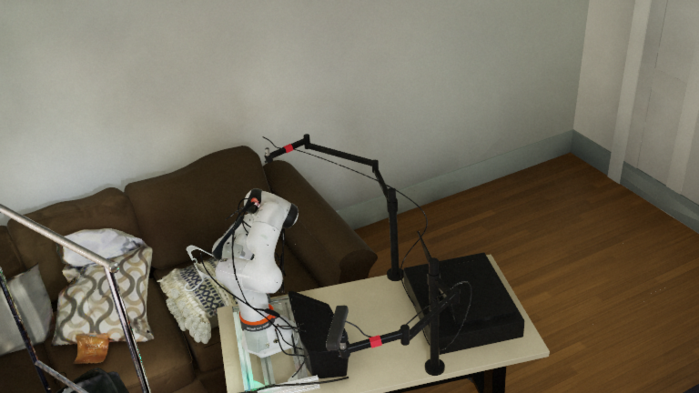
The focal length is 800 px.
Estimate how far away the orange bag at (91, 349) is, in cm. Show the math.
True size ≈ 12.9 cm
Edges: (77, 349), (107, 349)
Size in pixels = 107 − 77 = 30 px
Distance = focal length × true size ÷ size in pixels = 800 × 12.9 ÷ 30 = 344.0 cm
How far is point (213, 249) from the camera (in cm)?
336.7
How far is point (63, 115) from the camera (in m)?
3.762
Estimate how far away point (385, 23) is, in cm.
438.3
